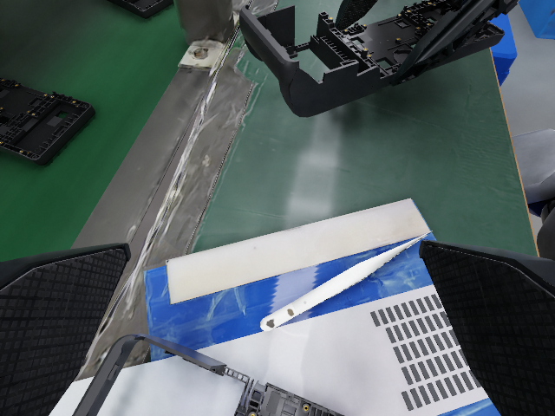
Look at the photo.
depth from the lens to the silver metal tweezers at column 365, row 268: Approx. 18.6 cm.
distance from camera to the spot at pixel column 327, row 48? Approx. 22.3 cm.
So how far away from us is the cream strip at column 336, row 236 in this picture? Approx. 20.7 cm.
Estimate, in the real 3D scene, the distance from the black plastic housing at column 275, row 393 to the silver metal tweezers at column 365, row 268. Approx. 9.2 cm.
